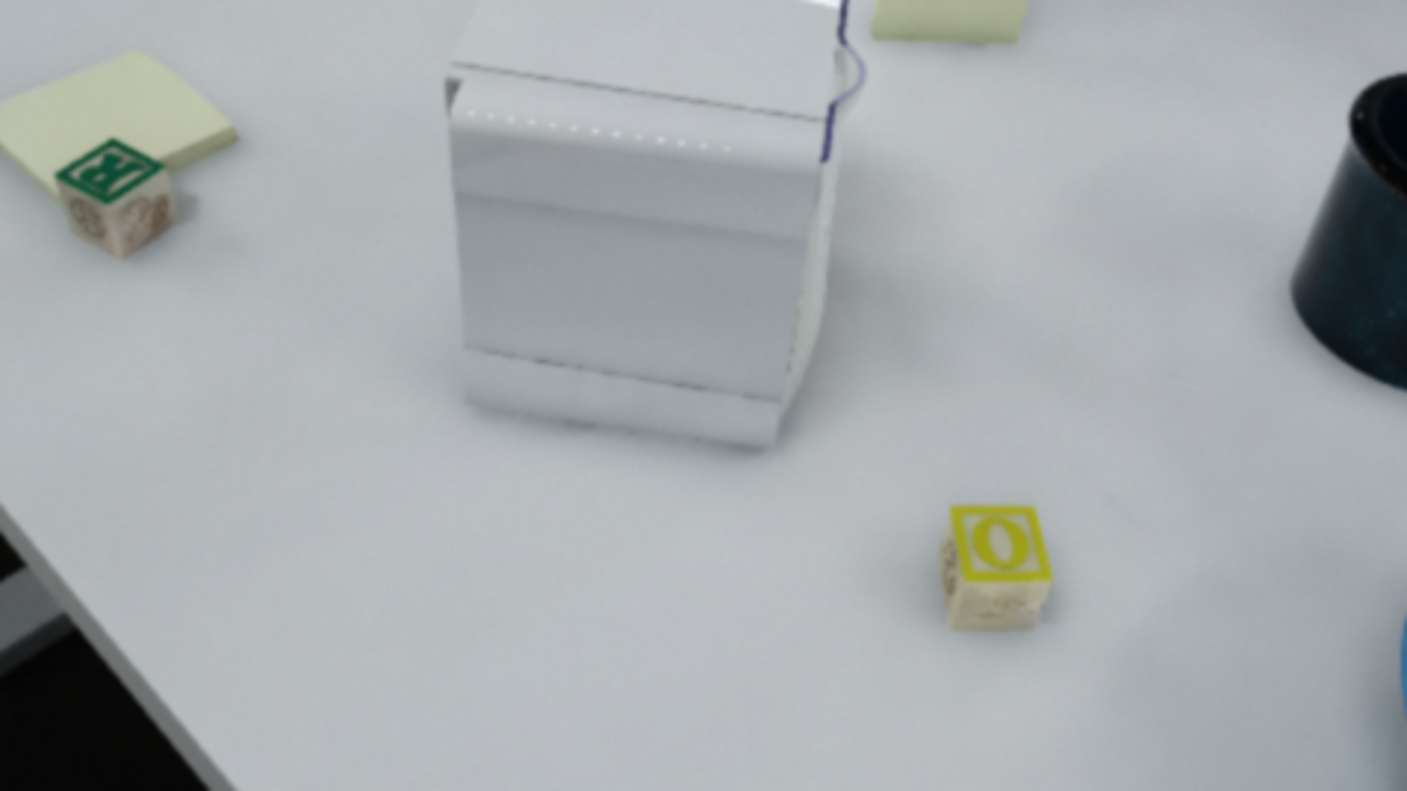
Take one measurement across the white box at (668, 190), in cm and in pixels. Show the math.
Physical size ~ 12.2 cm
Opposite edges: (451, 160), (831, 214)
Size in the image = sqrt((831 - 451)**2 + (214 - 160)**2) = 384 px
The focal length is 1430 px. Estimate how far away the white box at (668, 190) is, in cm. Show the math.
Distance from the camera = focal length * physical size / size in the image = 1430 * 12.2 / 384 = 45.4 cm
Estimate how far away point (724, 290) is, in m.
0.475
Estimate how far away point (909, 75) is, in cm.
71.9
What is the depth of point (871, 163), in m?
0.661
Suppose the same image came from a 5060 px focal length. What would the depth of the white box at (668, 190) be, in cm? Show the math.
Distance from the camera = focal length * physical size / size in the image = 5060 * 12.2 / 384 = 160.8 cm
